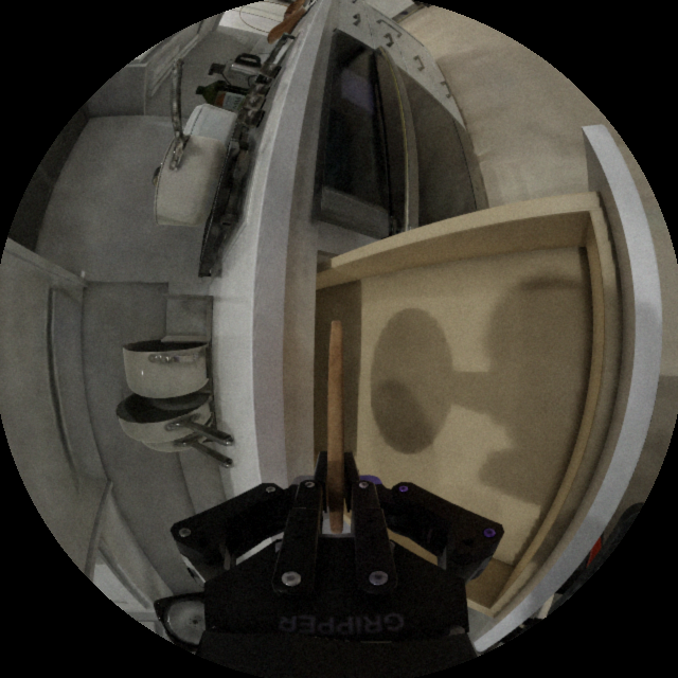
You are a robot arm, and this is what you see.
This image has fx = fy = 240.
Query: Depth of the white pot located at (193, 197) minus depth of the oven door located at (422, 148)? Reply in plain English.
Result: Around -112 millimetres, I think.
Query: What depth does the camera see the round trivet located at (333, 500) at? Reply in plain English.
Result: I'd estimate 108 millimetres.
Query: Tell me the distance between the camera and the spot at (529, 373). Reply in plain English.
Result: I'd estimate 173 millimetres.
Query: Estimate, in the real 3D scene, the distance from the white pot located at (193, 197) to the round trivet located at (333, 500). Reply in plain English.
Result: About 474 millimetres, straight-line.
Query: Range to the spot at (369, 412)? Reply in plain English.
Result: Maybe 357 millimetres.
